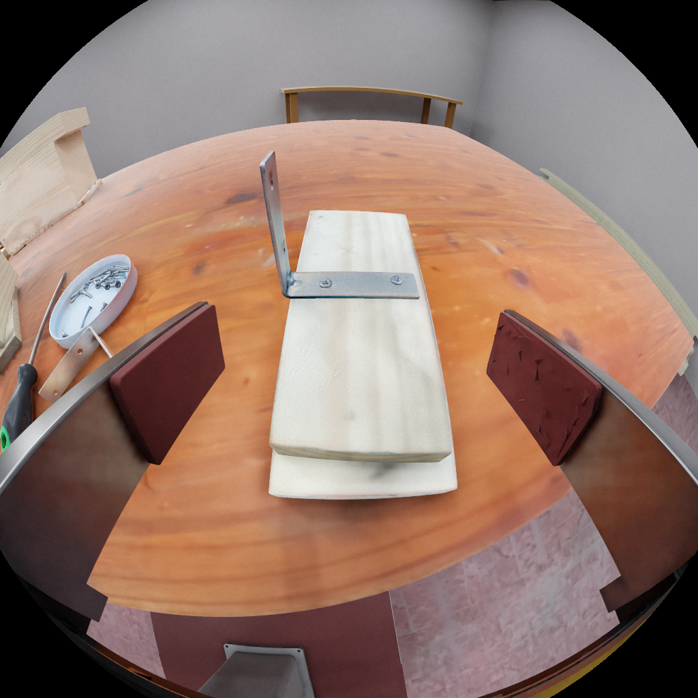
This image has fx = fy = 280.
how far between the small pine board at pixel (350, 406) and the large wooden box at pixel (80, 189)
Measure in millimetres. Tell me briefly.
The distance is about 708 millimeters.
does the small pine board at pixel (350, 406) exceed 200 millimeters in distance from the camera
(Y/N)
N
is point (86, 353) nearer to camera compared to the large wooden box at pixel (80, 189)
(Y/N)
Y
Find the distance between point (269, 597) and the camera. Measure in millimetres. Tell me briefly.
Depth: 77 millimeters.
